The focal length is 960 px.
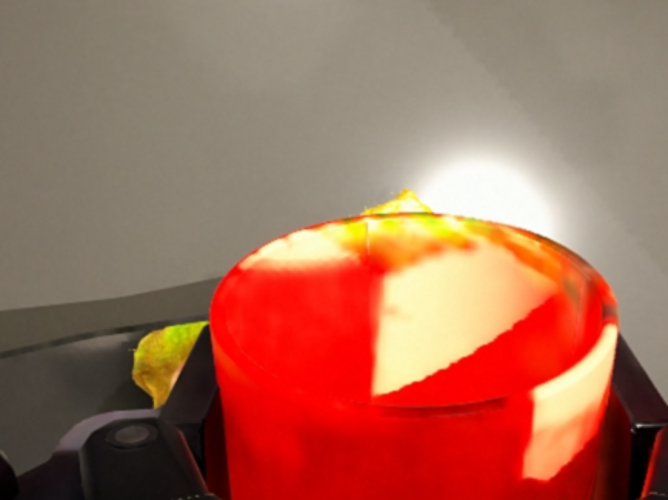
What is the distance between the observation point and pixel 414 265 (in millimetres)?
162

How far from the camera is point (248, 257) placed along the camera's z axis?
0.146 meters

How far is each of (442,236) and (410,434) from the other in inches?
2.12

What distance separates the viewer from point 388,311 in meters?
0.165

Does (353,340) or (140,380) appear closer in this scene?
(353,340)

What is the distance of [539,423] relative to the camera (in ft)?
0.375

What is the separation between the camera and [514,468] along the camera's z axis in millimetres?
116

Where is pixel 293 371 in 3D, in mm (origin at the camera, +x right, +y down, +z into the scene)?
(-7, 20, 161)

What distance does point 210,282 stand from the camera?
0.148m

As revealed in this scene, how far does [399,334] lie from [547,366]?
0.027 meters

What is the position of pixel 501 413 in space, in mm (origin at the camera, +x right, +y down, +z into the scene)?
(19, 19, 111)

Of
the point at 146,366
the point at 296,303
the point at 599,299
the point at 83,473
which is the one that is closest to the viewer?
the point at 83,473

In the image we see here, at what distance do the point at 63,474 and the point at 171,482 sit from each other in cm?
2.0

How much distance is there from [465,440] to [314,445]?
1.8 cm

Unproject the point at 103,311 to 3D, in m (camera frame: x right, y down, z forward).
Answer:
(-0.035, 0.009, 0.150)

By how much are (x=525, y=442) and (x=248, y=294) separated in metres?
0.050

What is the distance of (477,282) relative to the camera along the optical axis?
16.0 centimetres

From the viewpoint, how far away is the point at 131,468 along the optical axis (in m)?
0.106

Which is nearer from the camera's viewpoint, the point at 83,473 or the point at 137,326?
the point at 83,473

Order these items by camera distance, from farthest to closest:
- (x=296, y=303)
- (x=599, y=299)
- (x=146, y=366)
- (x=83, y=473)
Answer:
1. (x=146, y=366)
2. (x=296, y=303)
3. (x=599, y=299)
4. (x=83, y=473)

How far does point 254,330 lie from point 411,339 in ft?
0.104

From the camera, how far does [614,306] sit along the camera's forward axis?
0.130 meters

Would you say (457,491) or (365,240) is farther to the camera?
(365,240)
